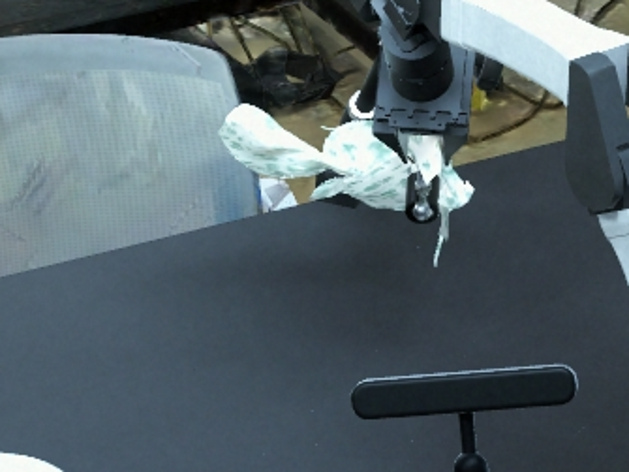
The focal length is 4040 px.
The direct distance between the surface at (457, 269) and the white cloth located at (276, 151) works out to 28 cm.
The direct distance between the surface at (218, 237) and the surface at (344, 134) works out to 29 cm.
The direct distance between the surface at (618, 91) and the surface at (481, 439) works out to 50 cm.
